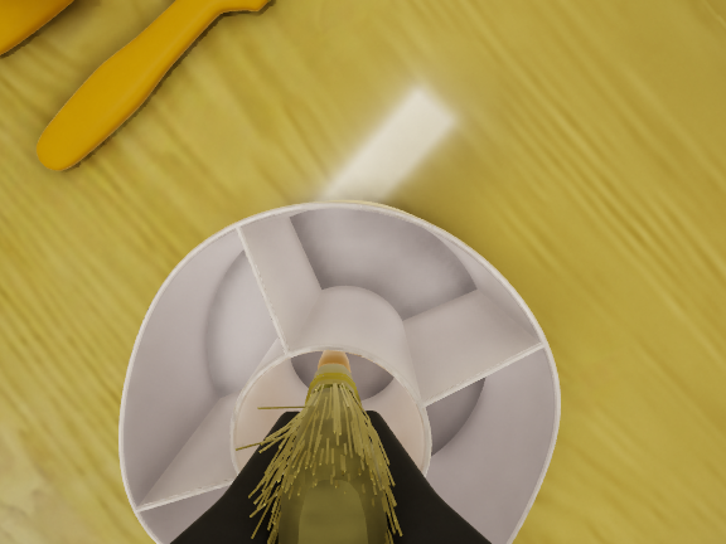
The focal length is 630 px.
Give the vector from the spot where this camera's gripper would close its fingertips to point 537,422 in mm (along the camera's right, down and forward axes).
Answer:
(57, 14, 74)

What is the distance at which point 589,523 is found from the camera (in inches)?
11.19

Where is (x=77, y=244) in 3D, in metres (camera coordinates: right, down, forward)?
(-0.127, -0.012, 0.273)

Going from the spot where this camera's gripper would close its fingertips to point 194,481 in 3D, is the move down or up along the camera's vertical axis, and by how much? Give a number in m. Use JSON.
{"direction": "down", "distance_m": 0.028}

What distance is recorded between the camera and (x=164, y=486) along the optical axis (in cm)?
18.2

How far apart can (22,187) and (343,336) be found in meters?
0.186

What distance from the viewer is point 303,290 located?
21.8 centimetres

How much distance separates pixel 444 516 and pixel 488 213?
20.6 cm

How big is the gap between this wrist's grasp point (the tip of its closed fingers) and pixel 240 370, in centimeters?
16.0

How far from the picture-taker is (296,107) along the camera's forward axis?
0.869ft

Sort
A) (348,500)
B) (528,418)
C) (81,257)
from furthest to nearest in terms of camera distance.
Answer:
(81,257), (528,418), (348,500)

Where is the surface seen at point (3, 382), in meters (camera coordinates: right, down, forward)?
(-0.166, 0.051, 0.281)

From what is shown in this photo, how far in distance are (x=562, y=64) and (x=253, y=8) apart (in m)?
0.126

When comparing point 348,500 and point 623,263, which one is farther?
point 623,263

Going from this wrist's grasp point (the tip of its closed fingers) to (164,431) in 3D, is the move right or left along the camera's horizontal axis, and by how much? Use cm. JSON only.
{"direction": "left", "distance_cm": 6.0}

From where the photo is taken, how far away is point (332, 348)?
0.520ft

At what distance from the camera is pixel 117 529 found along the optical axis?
28.8 cm

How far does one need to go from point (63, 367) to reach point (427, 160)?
187mm

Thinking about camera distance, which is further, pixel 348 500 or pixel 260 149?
pixel 260 149

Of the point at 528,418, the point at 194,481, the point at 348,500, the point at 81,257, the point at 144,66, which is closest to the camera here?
the point at 348,500

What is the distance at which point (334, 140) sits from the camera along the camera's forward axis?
26.6 centimetres

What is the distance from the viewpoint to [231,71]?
0.864 ft

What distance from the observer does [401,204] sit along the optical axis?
0.269m

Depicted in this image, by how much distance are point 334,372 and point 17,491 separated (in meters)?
0.244

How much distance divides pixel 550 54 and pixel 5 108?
0.760 ft

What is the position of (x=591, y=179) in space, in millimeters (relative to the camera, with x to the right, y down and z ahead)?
(93, -38, 267)

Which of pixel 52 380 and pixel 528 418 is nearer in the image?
pixel 528 418
